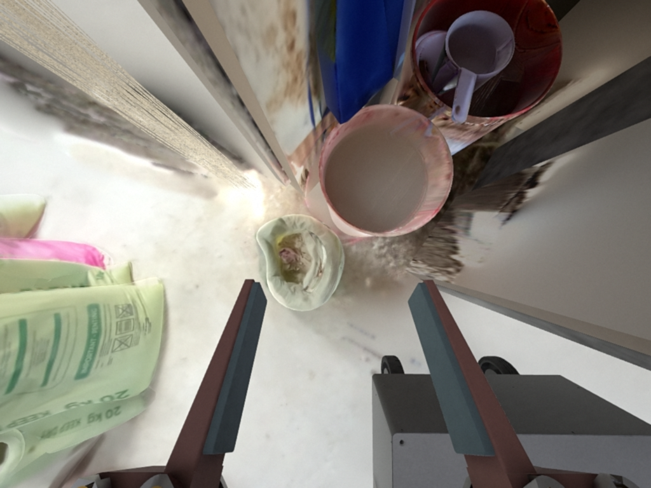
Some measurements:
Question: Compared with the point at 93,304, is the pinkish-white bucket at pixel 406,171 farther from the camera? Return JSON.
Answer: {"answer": false}

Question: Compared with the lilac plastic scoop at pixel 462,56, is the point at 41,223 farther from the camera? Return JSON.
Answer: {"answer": true}

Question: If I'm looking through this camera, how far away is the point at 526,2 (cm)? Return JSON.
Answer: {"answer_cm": 43.1}

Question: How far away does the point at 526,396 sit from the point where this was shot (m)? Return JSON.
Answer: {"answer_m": 0.503}

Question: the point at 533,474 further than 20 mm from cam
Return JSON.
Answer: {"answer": true}

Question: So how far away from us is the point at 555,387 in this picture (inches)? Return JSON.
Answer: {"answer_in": 21.0}

